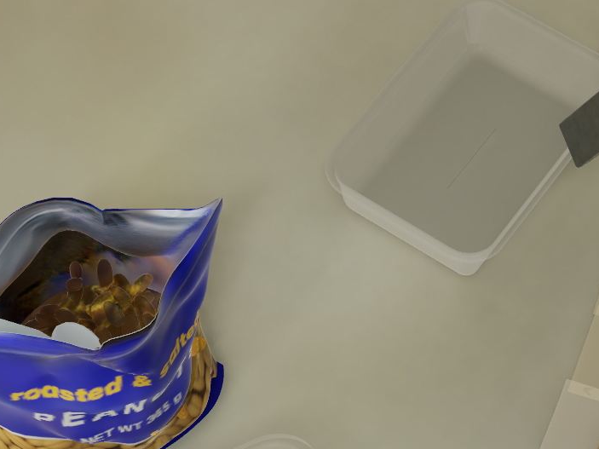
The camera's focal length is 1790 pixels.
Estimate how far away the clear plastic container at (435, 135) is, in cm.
109.6
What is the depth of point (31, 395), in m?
0.865
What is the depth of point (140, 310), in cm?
93.6
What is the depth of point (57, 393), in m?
0.865
